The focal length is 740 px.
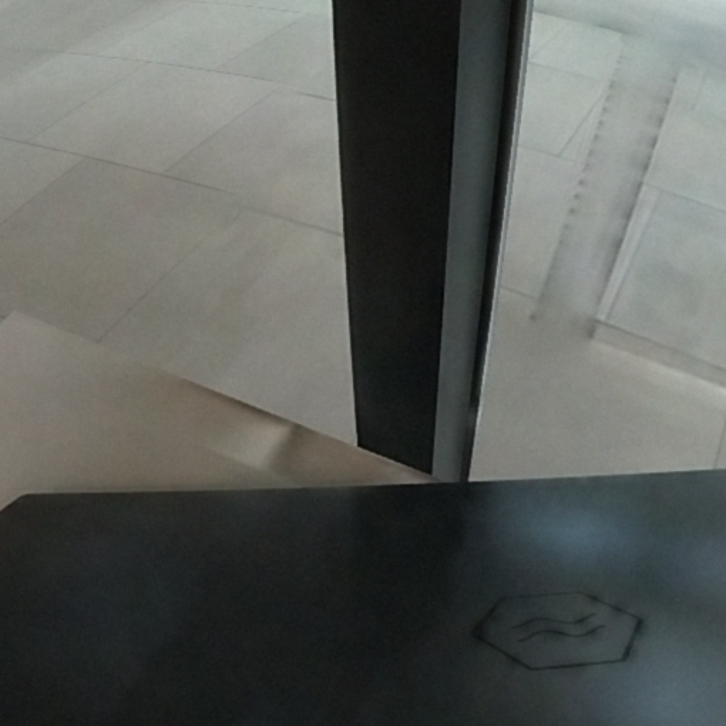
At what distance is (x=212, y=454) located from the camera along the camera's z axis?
316 mm

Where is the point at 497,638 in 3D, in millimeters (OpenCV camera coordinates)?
(30, 61, 153)

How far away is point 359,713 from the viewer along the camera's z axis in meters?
0.13

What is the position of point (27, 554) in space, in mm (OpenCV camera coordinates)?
(-107, 58, 210)

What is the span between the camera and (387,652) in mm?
149

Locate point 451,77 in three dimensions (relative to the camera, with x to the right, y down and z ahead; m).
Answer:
(0.030, -0.099, 0.241)

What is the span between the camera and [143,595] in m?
0.18

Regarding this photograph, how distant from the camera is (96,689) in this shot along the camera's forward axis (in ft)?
0.44

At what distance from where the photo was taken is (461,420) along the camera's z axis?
0.44 metres

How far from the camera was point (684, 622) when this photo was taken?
15.1 centimetres

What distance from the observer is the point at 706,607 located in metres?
0.16

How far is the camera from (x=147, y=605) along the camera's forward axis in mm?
175
